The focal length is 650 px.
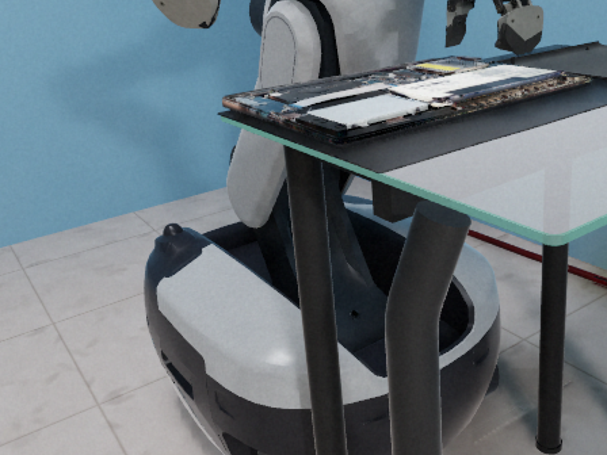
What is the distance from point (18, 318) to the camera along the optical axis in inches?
77.52

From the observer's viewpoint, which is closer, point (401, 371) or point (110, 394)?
point (401, 371)

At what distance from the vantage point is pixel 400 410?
0.55 m

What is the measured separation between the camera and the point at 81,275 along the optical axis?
7.191 ft

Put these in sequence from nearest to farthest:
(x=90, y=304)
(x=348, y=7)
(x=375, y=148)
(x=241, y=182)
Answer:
(x=375, y=148), (x=348, y=7), (x=241, y=182), (x=90, y=304)

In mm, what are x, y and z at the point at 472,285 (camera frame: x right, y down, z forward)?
(315, 107, 1206)

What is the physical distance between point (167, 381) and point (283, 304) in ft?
1.91

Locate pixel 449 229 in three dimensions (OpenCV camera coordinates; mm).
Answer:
(107, 1, 473)

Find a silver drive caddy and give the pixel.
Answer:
(388,104)

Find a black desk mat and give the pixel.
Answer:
[435, 141]

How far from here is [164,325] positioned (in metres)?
1.29

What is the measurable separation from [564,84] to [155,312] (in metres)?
0.91

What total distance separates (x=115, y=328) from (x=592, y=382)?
1.23 meters

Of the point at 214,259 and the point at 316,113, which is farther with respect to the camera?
the point at 214,259

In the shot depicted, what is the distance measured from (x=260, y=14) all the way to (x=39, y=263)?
4.984ft

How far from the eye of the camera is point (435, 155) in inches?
21.66

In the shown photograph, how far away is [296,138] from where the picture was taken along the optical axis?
0.64m

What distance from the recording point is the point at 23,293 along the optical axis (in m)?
2.12

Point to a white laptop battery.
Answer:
[434,94]

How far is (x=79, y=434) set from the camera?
1470 millimetres
